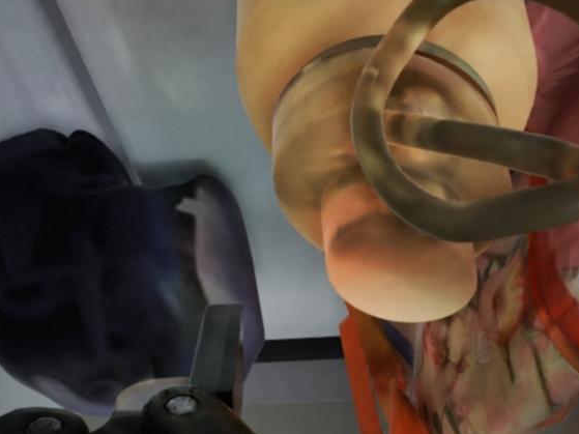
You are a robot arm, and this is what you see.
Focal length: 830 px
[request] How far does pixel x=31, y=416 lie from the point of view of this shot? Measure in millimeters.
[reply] 115 mm
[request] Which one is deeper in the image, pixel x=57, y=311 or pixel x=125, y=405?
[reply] pixel x=57, y=311
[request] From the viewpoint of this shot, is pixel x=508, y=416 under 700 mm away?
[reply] yes
